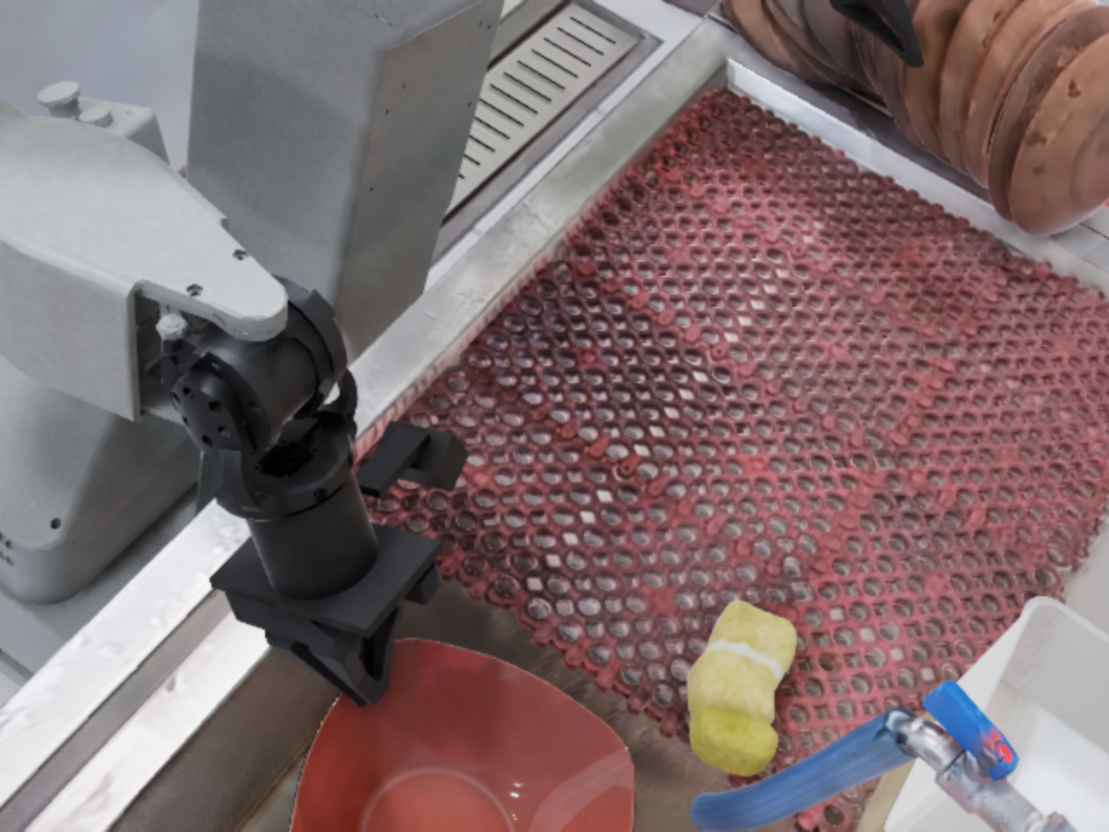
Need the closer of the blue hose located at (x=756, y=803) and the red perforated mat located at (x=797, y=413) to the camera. the blue hose
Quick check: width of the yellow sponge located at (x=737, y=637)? 5.2 cm
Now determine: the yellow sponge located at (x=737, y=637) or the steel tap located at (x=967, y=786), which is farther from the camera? the yellow sponge
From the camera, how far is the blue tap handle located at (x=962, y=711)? 54.9 cm
